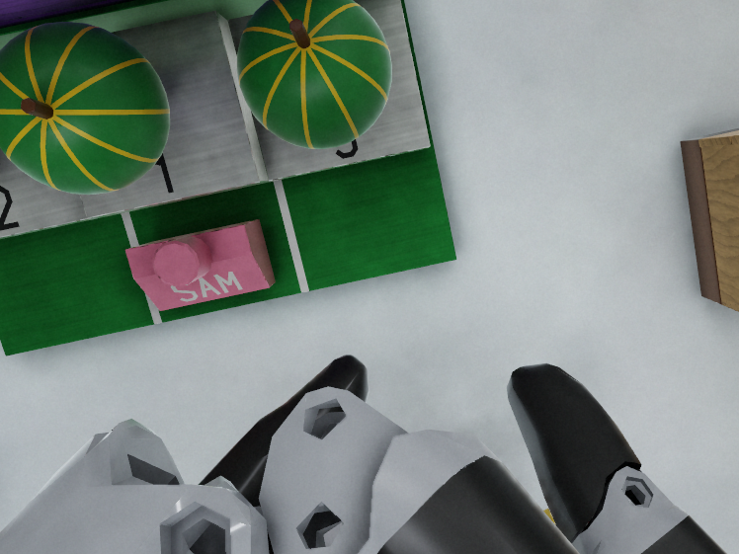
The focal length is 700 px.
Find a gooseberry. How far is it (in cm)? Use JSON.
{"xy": [316, 77], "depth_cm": 16.6}
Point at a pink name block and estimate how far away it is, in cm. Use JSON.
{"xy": [234, 274], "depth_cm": 24.0}
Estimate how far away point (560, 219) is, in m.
0.273
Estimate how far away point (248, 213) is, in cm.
25.6
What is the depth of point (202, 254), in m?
0.223
